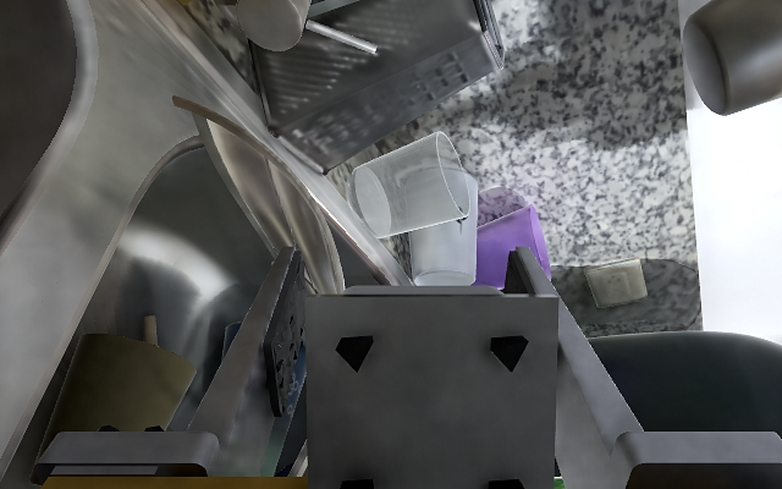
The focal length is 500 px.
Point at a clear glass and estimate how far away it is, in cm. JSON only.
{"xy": [408, 183], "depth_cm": 44.2}
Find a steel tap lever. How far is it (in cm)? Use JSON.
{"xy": [315, 28], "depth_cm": 30.9}
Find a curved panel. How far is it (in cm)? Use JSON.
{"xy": [291, 218], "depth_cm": 25.4}
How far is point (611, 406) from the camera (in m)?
0.10
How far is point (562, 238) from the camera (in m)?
0.67
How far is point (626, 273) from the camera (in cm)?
71.0
